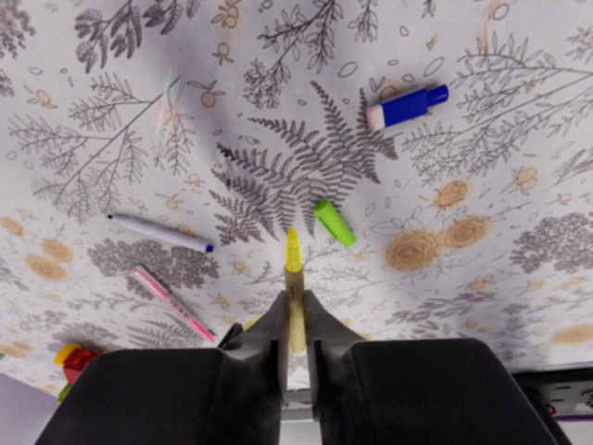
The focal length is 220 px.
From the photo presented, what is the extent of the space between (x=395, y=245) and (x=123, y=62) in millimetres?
222

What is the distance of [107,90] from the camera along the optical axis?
137mm

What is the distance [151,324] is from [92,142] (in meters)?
0.23

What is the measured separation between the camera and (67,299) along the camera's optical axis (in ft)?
0.87

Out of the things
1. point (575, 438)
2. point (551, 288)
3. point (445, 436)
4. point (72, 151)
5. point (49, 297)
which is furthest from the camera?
point (575, 438)

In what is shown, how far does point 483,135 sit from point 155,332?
39.2 centimetres

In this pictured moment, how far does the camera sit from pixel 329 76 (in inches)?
4.92

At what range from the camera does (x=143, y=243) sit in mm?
206

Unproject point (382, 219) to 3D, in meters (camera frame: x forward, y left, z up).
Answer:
(0.173, -0.067, 0.003)

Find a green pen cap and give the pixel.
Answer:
[340, 233]

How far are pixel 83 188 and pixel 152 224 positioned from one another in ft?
0.19

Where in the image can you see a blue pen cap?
(391,112)

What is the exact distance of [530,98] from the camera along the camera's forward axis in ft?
0.41

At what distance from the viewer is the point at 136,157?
0.524 ft

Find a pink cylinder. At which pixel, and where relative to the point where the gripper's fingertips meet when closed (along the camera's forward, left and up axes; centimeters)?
[152,286], offset (8.6, 14.5, -2.5)

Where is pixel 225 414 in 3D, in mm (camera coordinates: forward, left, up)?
(34, 11, -29)

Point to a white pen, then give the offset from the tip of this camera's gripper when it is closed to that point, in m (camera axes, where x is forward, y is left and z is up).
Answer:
(181, 241), offset (0.050, 0.097, 0.024)

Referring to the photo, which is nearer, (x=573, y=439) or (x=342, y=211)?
(x=342, y=211)

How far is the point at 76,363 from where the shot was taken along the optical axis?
303 mm

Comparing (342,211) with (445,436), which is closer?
(445,436)

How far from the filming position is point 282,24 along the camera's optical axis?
0.11 meters
